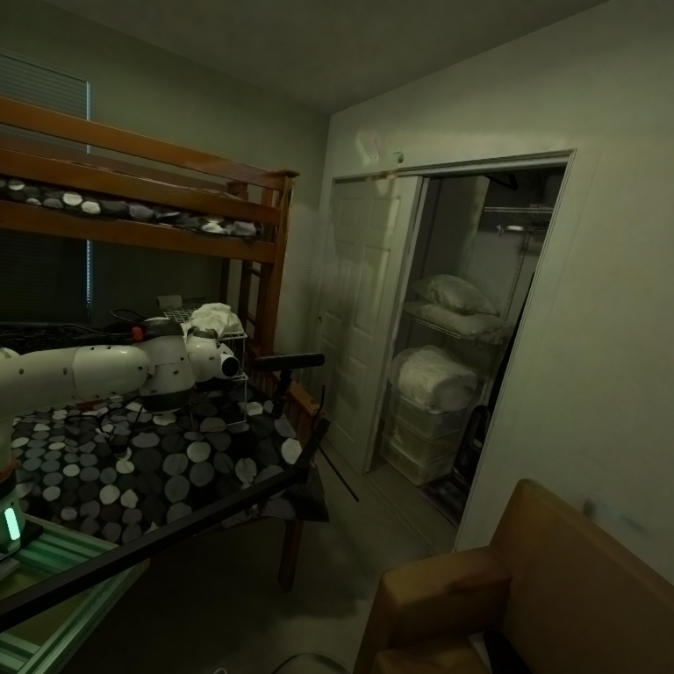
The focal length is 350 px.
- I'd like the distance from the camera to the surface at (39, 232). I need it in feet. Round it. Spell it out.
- Four feet.
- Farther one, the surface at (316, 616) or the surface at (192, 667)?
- The surface at (316, 616).
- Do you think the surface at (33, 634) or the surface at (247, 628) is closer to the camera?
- The surface at (33, 634).
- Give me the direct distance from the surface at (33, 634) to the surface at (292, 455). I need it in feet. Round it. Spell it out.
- Three feet.
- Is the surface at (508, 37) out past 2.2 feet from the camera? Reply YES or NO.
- YES.
